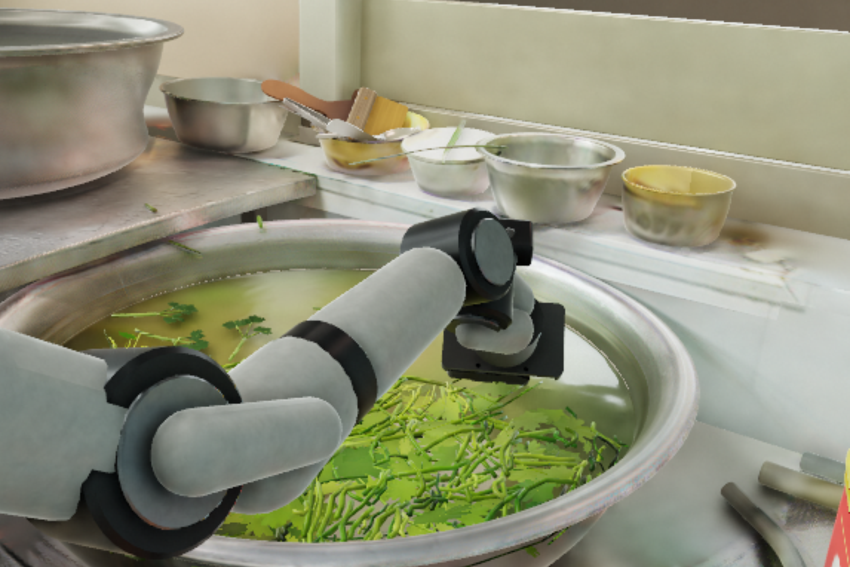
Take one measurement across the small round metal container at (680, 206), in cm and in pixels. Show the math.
Physical size ~ 11.6 cm
Edge pixels: (621, 202), (728, 210)
Apparent size = sqrt((728 - 621)**2 + (210 - 202)**2) = 107 px
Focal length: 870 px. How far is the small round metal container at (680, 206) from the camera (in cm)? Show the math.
Depth = focal length * physical size / apparent size = 870 * 11.6 / 107 = 94.3 cm
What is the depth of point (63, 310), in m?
0.90
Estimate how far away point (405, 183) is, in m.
1.21
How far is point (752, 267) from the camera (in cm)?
94.0
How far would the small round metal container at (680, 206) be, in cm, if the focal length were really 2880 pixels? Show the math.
Depth = focal length * physical size / apparent size = 2880 * 11.6 / 107 = 312.2 cm
